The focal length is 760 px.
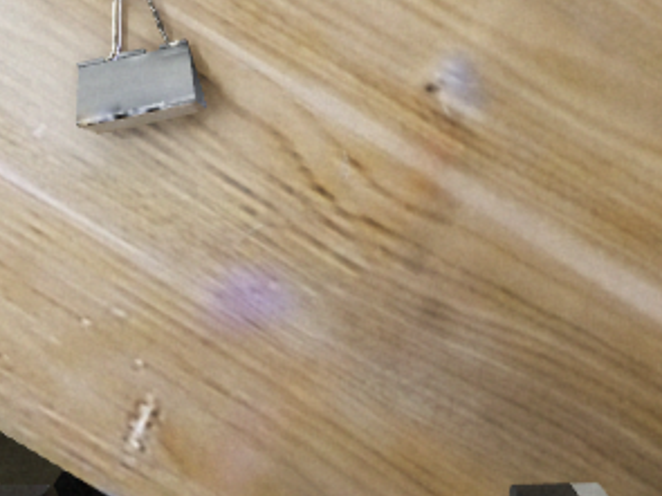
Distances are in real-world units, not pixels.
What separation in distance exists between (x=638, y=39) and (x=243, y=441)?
26.9 centimetres

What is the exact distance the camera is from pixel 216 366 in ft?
1.231

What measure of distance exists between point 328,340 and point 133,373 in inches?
3.77

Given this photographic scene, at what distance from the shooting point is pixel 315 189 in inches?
14.20

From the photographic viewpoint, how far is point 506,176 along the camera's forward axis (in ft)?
1.188

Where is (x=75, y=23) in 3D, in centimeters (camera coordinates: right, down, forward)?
(-12.0, -10.6, 34.3)

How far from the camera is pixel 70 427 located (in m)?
0.379

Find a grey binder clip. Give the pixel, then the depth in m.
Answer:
(151,86), 0.327 m

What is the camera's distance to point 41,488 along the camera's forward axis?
131 mm

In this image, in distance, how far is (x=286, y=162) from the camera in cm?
35.8

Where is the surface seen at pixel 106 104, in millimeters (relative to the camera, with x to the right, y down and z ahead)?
(-98, -64, 324)

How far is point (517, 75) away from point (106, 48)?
0.194 metres

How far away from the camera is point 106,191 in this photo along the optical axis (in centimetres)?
35.8

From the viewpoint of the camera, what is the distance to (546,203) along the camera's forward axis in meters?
0.365
